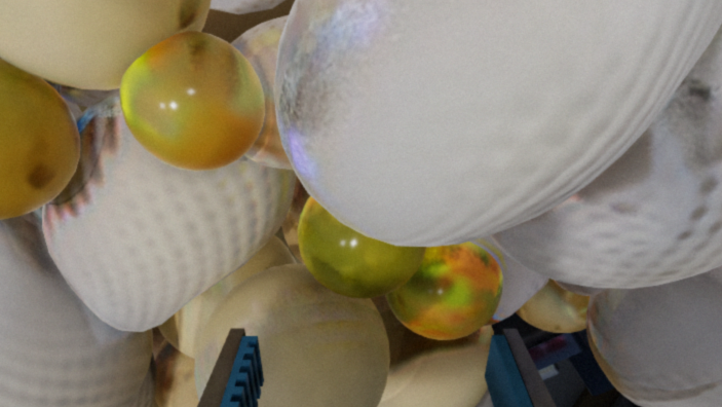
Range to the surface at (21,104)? 134mm
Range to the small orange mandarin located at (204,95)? 135mm
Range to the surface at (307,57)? 85mm
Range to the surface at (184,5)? 137mm
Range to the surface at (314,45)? 84mm
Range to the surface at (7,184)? 133mm
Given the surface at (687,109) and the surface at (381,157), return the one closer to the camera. the surface at (381,157)
